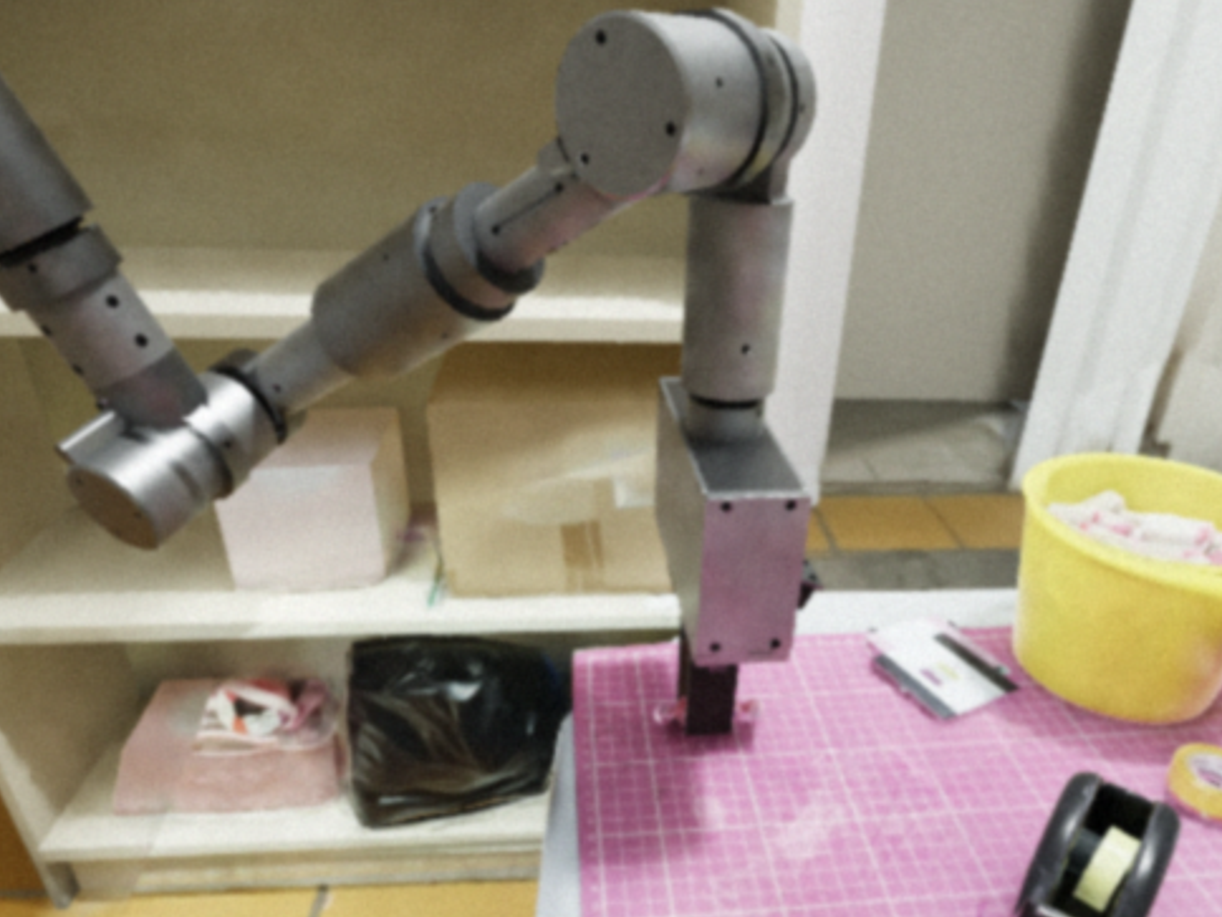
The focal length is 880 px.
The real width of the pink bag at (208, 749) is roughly 0.184 meters.
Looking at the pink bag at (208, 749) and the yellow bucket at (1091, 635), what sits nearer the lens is the yellow bucket.
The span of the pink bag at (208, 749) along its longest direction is 0.265 meters.
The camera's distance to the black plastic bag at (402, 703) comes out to 1.122 meters.
